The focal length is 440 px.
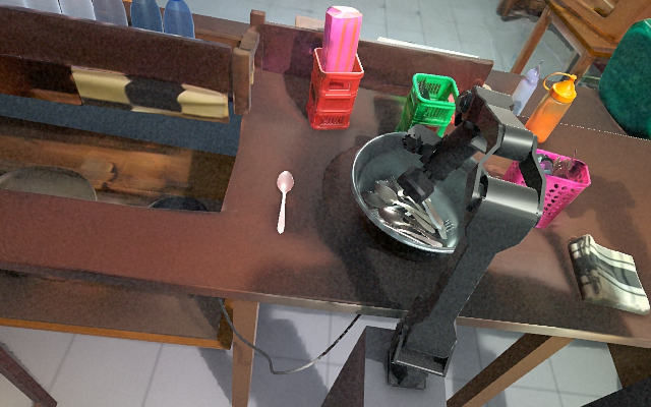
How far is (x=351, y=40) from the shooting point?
0.978 meters

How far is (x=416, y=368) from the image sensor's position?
678 millimetres

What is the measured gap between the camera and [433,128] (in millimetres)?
1035

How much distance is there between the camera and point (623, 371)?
1.735 metres

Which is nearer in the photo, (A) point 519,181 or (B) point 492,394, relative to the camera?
(A) point 519,181

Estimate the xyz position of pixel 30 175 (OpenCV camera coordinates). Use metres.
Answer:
(-0.865, -0.082, 1.297)

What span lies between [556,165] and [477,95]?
1.189 feet

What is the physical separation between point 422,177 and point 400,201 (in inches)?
7.85

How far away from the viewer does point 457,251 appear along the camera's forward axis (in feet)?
1.925

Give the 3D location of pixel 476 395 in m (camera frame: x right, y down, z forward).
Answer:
(0.429, 0.545, 1.259)

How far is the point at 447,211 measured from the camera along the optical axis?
0.996 m

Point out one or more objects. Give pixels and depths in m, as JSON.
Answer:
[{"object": "steel spoon", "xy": [286, 178], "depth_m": 0.981}, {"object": "pink plastic basket", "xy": [577, 166], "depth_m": 0.939}]

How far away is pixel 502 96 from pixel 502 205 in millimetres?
270

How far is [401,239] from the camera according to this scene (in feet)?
2.581

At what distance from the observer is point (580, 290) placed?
91.7 cm

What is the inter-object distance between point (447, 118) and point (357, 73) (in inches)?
9.01

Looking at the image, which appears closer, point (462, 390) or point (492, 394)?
point (492, 394)

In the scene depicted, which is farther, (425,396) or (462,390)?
(462,390)
